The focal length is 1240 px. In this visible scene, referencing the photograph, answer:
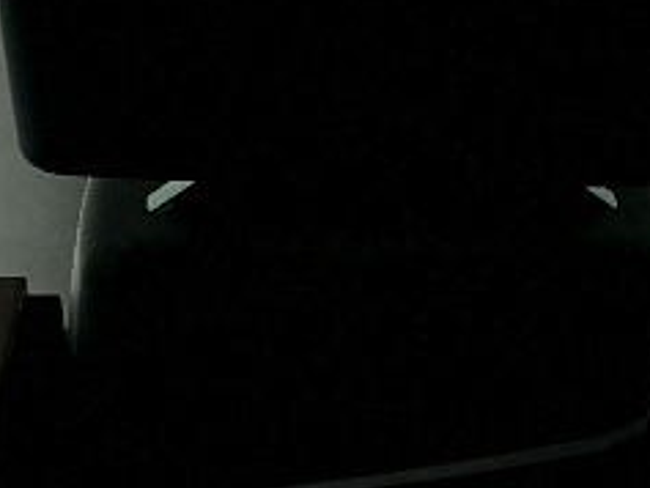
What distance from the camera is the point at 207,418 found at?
89mm

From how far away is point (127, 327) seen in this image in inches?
3.44

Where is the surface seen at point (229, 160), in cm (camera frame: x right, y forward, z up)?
(-0.6, 7.1, 0.5)

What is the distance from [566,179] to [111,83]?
0.027m

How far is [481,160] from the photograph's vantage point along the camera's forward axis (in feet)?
0.235

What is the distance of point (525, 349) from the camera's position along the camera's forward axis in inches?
3.51

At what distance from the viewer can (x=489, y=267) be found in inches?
3.51

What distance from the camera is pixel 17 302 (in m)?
0.100

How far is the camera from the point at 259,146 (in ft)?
0.231

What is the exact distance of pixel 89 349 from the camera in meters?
0.089

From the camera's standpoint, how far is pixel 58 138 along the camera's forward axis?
70 millimetres

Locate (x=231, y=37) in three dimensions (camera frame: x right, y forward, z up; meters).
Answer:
(-0.005, 0.066, 0.011)

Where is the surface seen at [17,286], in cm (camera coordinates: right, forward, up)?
(-2.5, 10.2, -0.3)

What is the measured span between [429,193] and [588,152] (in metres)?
0.023
